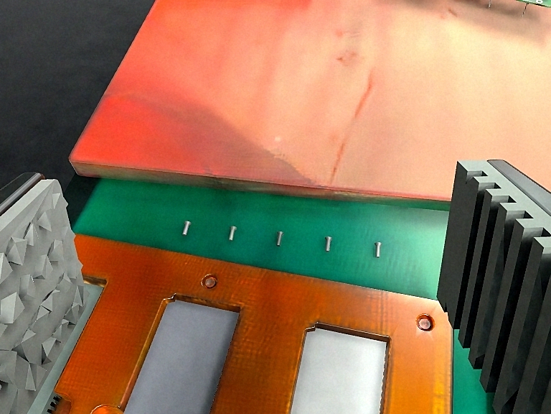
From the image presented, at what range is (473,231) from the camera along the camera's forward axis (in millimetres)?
64

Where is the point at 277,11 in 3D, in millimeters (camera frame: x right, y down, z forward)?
(2, -198, 478)

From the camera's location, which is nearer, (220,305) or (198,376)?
(198,376)

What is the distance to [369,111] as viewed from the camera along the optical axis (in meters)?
0.39

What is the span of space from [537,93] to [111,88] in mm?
369

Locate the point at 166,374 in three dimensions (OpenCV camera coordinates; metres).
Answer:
(-0.059, 0.091, 0.258)

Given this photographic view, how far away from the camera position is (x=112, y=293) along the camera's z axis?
283 millimetres

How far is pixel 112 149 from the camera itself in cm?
38.1

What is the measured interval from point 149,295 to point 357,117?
220mm

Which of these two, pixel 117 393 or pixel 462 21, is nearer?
pixel 117 393

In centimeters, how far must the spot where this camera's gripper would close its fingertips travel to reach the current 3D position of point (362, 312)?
20.9

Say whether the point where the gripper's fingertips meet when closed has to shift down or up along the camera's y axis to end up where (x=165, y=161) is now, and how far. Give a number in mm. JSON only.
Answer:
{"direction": "up", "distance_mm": 41}

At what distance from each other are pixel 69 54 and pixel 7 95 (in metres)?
0.27

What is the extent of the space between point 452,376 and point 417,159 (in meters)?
0.17

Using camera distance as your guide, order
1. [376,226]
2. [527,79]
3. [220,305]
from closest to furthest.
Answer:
[220,305] → [376,226] → [527,79]

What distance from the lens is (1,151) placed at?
148.2 cm

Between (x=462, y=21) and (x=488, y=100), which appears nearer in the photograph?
(x=488, y=100)

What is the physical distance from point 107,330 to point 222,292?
0.223ft

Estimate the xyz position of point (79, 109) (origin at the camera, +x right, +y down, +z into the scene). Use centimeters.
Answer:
(-65.6, -32.5, 158.0)

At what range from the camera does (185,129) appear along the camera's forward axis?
1.284ft

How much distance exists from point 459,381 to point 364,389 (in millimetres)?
69

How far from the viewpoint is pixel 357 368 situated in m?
0.25

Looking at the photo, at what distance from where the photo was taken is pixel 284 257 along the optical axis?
33.4cm

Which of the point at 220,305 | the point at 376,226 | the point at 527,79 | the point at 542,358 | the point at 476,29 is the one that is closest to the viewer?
the point at 542,358

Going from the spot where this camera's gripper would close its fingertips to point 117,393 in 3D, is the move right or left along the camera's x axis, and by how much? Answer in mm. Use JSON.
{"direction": "left", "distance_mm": 82}

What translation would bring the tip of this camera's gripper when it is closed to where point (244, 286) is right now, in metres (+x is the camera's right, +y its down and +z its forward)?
(-0.017, 0.042, 0.208)

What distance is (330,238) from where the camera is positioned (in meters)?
0.34
